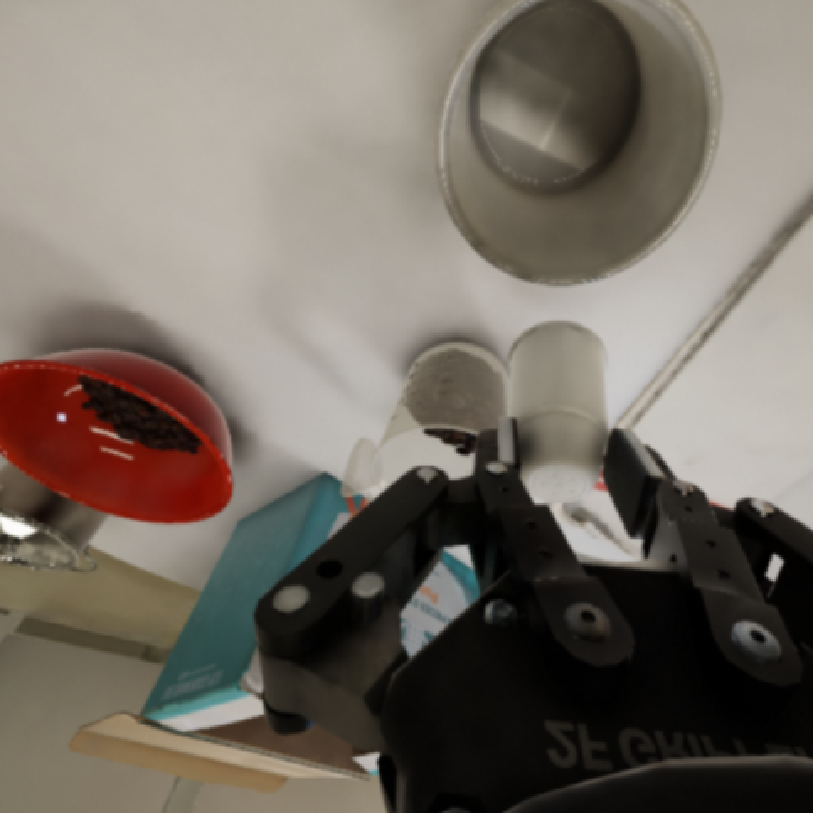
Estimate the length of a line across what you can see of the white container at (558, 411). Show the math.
True span: about 3.7 cm
Endpoints: (508, 413), (607, 411)
Span in pixels = sqrt((607 - 508)^2 + (413 - 411)^2) = 99 px
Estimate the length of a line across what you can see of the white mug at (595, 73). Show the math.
True span: about 6.9 cm
Endpoints: (449, 73), (718, 73)
Span in pixels = 718 - 449 = 269 px
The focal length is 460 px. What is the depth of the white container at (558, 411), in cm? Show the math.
Distance from the camera = focal length * true span / span in pixels = 460 * 3.7 / 99 = 17.2 cm
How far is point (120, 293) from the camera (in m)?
0.290
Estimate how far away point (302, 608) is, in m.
0.076
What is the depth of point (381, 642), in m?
0.079
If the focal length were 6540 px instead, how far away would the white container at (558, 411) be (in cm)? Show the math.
Distance from the camera = focal length * true span / span in pixels = 6540 * 3.7 / 99 = 244.4 cm
